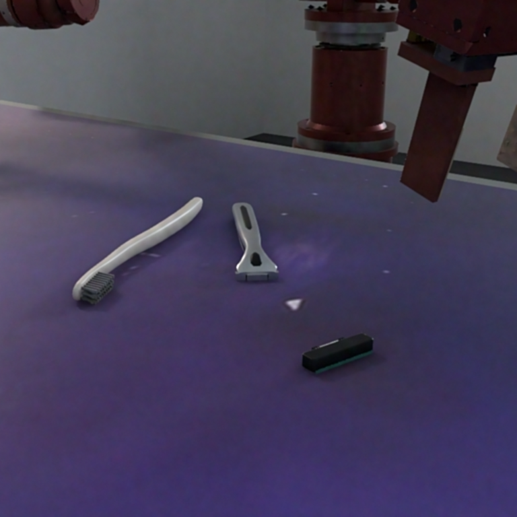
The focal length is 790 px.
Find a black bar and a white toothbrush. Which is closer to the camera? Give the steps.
Black bar: pixel (325, 357), depth ≈ 37.0 cm
White toothbrush: pixel (91, 287), depth ≈ 44.1 cm
Comparison: 37.0 < 44.1
Answer: black bar
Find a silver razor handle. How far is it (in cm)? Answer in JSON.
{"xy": [246, 222], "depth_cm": 53.7}
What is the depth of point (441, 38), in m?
0.338
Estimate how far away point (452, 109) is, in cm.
37.1
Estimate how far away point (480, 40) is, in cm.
33.2
